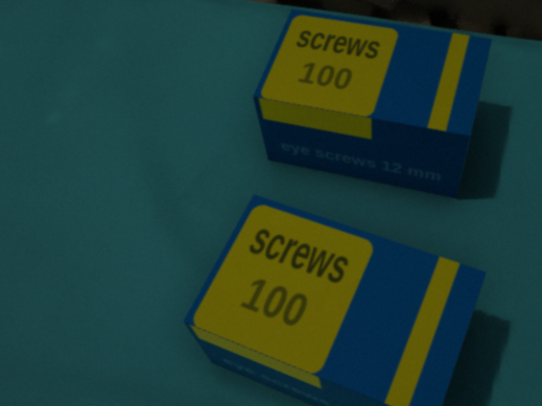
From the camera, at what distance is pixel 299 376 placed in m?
0.141

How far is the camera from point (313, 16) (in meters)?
0.191

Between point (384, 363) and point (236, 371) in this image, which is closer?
point (384, 363)

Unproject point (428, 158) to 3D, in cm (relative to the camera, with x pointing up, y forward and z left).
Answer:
(1.2, 17.4, -4.3)

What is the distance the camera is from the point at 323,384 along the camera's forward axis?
138mm

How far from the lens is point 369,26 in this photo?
0.186m

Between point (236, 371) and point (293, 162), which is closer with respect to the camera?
point (236, 371)

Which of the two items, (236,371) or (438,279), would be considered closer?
(438,279)

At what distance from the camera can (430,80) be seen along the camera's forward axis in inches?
6.78

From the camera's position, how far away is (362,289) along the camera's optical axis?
5.62 inches

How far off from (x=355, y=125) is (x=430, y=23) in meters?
0.349

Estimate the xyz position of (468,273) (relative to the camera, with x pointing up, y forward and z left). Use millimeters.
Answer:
(-16, 141, -44)

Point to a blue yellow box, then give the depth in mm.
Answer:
(347, 109), 171 mm

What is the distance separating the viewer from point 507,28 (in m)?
0.453

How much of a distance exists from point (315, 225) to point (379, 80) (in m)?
0.048

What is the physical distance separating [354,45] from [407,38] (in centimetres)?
1.5

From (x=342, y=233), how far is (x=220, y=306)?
0.109 feet

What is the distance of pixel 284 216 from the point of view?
156 mm
